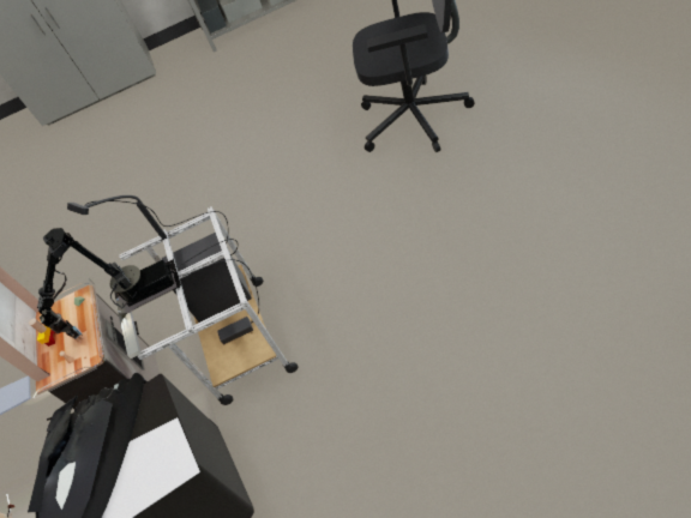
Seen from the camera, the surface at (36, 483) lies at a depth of one hundred eighty-two centimetres.
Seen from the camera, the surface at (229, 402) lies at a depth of two hundred forty-three centimetres.
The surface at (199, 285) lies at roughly two hundred thirty-six centimetres from the camera.
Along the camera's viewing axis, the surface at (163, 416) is one hundred ninety-one centimetres out.
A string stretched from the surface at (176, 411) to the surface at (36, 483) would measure forty-seven centimetres.
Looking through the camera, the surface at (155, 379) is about two hundred one centimetres away.
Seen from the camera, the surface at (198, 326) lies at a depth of two hundred five centimetres.
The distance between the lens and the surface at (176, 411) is one hundred ninety-one centimetres.
